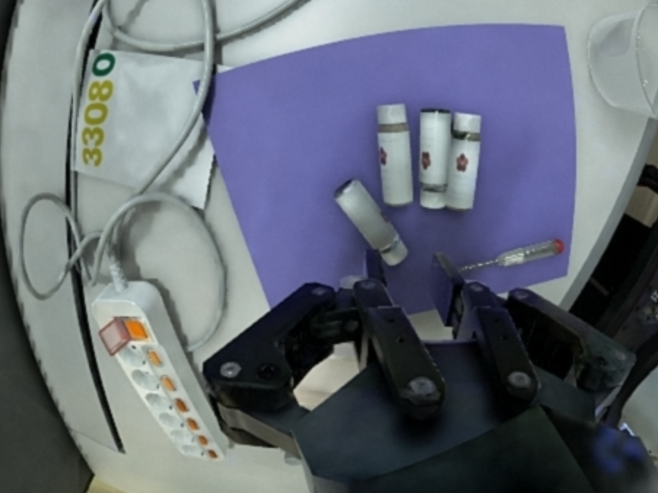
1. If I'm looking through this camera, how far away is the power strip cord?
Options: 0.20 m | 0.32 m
0.20 m
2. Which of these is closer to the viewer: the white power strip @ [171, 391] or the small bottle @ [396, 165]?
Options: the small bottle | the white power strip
the small bottle
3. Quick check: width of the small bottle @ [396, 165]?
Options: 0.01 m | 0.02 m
0.02 m
